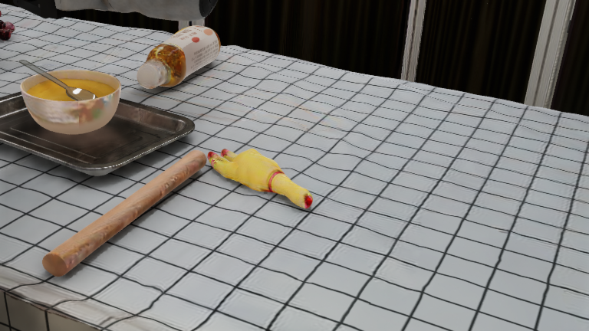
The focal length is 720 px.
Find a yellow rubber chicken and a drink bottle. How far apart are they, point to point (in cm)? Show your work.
Yellow rubber chicken: at (251, 170), depth: about 77.1 cm
Drink bottle: at (181, 63), depth: about 103.1 cm
Difference in the image plane: about 19.1 cm
Depth difference = 103.1 - 77.1 = 26.0 cm
Straight-line distance = sqrt(difference in the image plane^2 + depth difference^2) = sqrt(19.1^2 + 26.0^2) = 32.3 cm
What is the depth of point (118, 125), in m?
0.909
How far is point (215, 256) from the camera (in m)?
0.654
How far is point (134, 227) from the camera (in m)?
0.693
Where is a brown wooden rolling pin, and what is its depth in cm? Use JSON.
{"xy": [54, 261], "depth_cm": 60.4}
